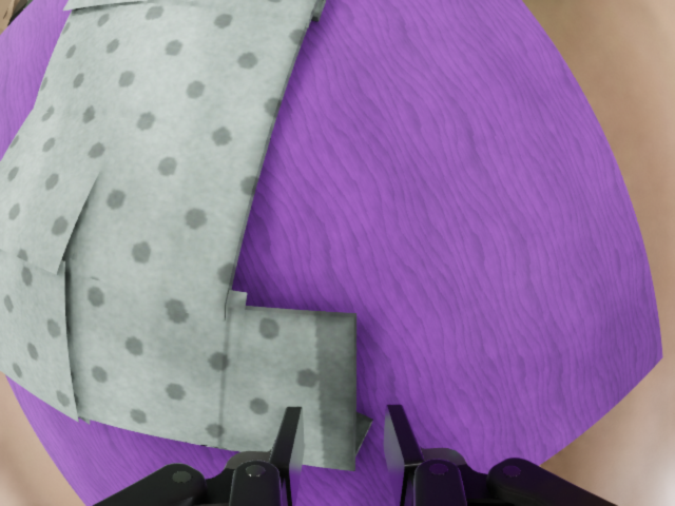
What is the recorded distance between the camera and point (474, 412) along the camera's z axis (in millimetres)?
138

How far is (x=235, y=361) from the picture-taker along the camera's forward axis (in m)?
0.12

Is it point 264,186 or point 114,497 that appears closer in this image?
point 114,497

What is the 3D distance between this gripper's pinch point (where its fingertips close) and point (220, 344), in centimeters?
5.7

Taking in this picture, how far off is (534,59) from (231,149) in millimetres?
159

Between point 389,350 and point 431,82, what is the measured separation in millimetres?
121

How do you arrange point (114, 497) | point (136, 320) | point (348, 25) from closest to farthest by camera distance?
point (114, 497) → point (136, 320) → point (348, 25)

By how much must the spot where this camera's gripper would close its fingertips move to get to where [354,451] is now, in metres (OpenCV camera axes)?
(0.005, 0.023, 0.016)

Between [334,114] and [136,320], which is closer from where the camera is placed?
[136,320]

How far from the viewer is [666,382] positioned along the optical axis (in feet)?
0.71

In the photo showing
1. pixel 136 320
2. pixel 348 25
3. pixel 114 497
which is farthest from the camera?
pixel 348 25

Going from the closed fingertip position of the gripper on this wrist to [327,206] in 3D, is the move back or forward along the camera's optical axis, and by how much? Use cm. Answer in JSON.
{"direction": "forward", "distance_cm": 2.1}

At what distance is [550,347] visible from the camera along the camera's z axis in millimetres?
137

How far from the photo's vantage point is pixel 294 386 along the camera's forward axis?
0.12m

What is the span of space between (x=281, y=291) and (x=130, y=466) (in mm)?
147

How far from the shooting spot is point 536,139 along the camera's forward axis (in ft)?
0.44

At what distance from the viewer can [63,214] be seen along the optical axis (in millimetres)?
100

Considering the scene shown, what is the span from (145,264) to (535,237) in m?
0.17

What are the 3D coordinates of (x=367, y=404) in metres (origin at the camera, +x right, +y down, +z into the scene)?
(0.013, 0.068, 0.138)

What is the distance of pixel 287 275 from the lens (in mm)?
136

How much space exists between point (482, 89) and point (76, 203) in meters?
0.18

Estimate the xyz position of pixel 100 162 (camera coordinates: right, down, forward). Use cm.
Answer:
(-9.8, -3.7, 11.0)

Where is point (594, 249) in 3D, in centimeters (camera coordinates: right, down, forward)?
(13.3, -0.2, 13.6)

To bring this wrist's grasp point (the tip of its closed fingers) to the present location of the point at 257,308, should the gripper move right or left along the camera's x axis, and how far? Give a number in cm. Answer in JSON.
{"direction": "left", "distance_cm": 3.3}

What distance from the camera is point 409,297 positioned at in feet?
0.45

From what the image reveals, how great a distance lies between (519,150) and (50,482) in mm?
545

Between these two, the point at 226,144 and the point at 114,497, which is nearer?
the point at 114,497
